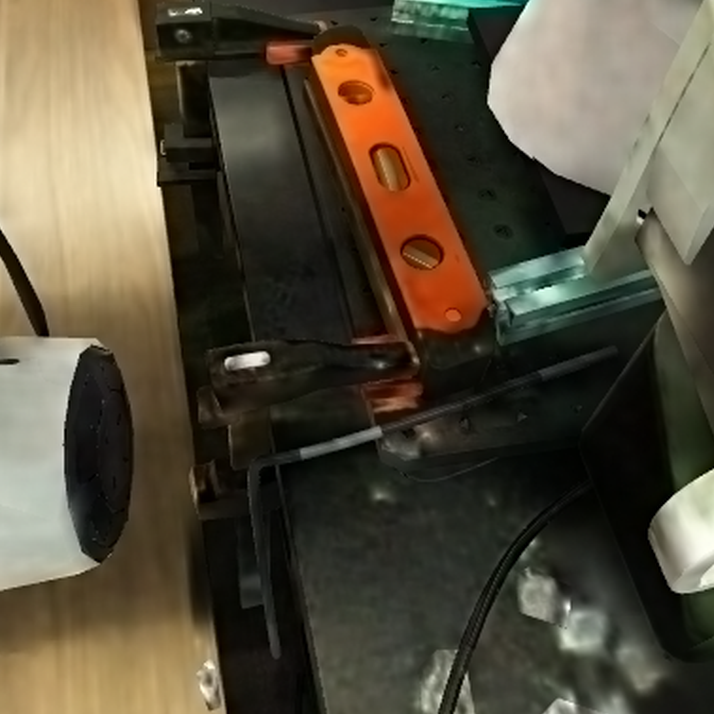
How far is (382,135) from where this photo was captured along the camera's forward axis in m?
0.42

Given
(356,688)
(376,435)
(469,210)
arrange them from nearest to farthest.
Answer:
(356,688) → (376,435) → (469,210)

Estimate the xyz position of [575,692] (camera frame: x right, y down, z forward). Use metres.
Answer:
(0.079, 0.123, 0.339)

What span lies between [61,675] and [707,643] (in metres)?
0.28

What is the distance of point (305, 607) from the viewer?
1.128 feet

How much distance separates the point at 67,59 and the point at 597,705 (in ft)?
1.83

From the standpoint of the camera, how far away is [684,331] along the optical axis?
25.9cm

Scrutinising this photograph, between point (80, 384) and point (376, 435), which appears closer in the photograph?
point (80, 384)

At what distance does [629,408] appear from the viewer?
1.087 ft

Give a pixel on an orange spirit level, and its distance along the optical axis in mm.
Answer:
(363, 135), 423 mm

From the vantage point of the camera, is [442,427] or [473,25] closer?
[442,427]

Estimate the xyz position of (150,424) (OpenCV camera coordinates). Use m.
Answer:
(-0.118, 0.037, 0.475)

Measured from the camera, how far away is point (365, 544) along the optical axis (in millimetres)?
359

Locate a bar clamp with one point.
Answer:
(318,363)

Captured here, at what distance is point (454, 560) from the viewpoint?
0.36 m

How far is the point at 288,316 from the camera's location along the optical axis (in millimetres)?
413

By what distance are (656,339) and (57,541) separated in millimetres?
207

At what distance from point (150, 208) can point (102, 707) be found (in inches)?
12.10

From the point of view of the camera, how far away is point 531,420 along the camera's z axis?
38.3 centimetres
